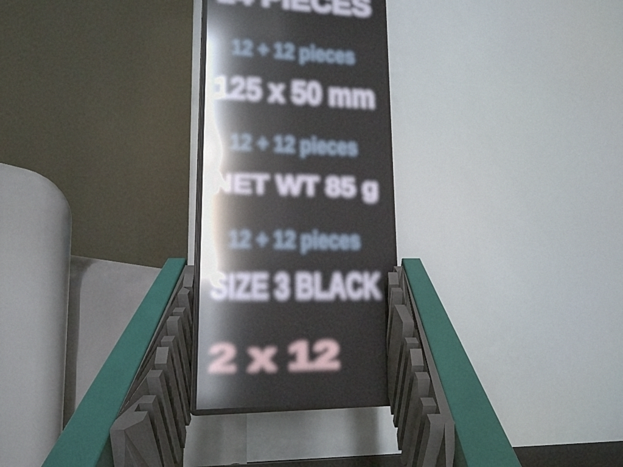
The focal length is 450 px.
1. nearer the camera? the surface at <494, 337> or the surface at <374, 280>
the surface at <374, 280>
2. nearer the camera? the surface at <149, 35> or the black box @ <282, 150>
the black box @ <282, 150>
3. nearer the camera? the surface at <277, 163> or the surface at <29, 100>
the surface at <277, 163>
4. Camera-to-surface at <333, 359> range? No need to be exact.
0.10 metres
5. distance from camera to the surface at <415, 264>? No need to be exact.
0.10 metres
